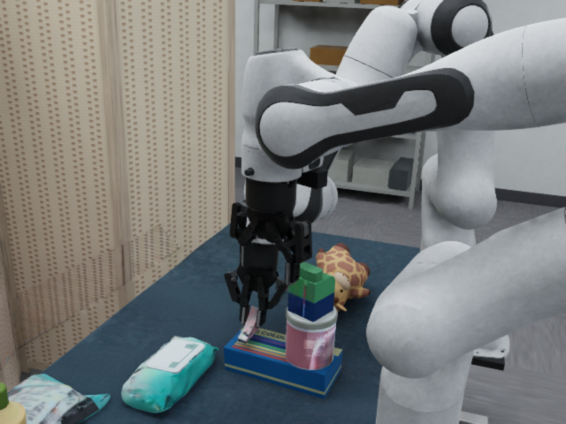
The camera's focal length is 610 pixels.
Operator: Find the depth of the surface at column 141, row 234. Tell me briefly.
Robot: Approximately 83.4 inches.
Operator: Range to the pink block at column 245, row 334? Tell me briefly.
Robot: Looks like 46.4 inches.
Operator: Quick one: depth of the blue box at column 263, row 365? Tell me briefly.
Robot: Approximately 45.4 inches.
Operator: Give an estimate of the distance between the blue box at column 263, row 365 and the wet wipes pack at column 150, row 392. Tell me briefly.
Robot: About 8.5 inches.
Operator: Could you estimate how much farther the wet wipes pack at column 150, row 392 is from the camera than the surface at column 400, row 401? Tell me briefly.
Robot: My estimate is 11.3 inches.
Operator: Find which of the round can at column 306, row 354 and the surface at column 48, row 208 lies farther from the camera. Tell me briefly.
Robot: The surface at column 48, row 208 is more distant.
Operator: What's nearer the camera in this picture, the surface at column 414, row 414 or the surface at column 458, row 25? Tell me briefly.
Robot: Going with the surface at column 414, row 414.
Operator: What's the distance from my viewpoint to the surface at column 526, row 359? Tell me briefly.
Robot: I'd estimate 102.1 inches.
